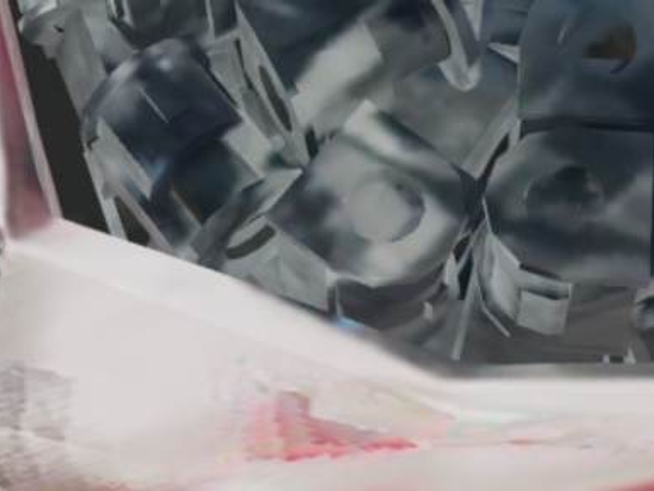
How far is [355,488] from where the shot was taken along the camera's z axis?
0.391 metres

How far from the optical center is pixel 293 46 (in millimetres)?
384

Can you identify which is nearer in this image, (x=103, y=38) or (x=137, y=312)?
(x=137, y=312)

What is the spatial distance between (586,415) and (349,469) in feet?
0.179

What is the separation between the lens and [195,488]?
0.399 meters

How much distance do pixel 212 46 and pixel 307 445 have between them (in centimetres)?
8.0

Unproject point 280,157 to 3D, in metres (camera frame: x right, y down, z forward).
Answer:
(-0.009, -0.016, 0.389)

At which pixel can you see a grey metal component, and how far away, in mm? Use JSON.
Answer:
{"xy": [585, 253], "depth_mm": 357}

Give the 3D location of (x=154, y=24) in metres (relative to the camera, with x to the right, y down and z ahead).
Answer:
(-0.033, -0.042, 0.396)

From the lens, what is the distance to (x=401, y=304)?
370mm

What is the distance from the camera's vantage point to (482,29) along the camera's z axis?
1.344ft

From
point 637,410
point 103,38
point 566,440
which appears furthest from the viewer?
point 103,38

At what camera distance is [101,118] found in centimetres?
38.4

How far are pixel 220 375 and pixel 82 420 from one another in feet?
0.116

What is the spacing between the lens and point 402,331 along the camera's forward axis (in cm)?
38.3

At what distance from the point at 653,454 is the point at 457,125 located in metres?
0.077

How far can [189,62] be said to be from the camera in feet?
1.268
